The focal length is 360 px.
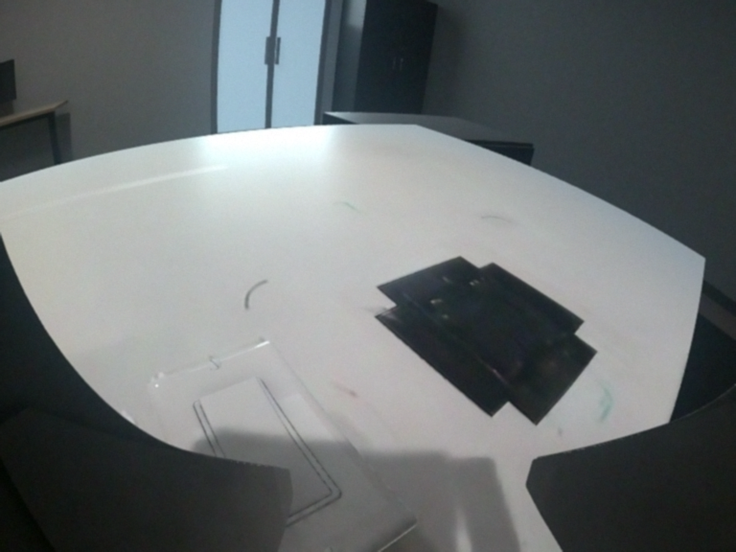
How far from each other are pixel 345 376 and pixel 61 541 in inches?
7.15

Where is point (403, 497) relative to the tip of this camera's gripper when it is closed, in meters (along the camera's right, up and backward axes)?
(0.002, -0.036, -0.044)

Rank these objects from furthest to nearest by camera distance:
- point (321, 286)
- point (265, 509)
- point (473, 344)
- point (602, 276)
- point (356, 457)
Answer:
point (602, 276)
point (321, 286)
point (473, 344)
point (356, 457)
point (265, 509)

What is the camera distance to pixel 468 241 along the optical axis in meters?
0.355

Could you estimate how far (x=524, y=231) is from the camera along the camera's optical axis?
40.1cm

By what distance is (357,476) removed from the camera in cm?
11.8

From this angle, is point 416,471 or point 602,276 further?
point 602,276

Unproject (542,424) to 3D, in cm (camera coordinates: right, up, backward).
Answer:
(9.8, -8.3, -17.6)

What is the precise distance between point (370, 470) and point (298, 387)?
4.8cm

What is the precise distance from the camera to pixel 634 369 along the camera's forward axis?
0.216 metres

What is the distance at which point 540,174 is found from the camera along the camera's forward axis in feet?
2.220

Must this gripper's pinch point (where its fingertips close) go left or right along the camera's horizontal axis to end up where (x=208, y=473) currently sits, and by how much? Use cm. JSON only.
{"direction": "left", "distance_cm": 3.8}

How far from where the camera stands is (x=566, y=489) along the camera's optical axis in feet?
0.233

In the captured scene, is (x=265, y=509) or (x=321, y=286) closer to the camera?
(x=265, y=509)

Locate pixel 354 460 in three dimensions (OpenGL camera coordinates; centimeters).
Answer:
(-0.5, -6.9, -12.4)

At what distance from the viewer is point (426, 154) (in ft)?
2.147

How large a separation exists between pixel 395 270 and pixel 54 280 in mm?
291

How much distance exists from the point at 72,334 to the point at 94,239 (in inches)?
5.61

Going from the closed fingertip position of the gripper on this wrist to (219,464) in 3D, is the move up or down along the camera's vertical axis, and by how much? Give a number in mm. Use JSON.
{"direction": "up", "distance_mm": 30}

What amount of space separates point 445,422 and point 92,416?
17.4 centimetres

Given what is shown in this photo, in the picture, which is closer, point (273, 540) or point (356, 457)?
point (273, 540)

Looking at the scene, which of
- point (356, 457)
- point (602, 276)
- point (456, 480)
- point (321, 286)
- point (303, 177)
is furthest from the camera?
point (303, 177)

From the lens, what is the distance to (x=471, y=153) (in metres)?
0.729

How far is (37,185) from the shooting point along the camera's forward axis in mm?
390

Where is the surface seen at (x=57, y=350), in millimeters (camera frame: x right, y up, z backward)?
(-26, -6, -22)

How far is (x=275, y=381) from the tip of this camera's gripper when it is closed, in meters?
0.080

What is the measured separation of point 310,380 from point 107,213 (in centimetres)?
32.0
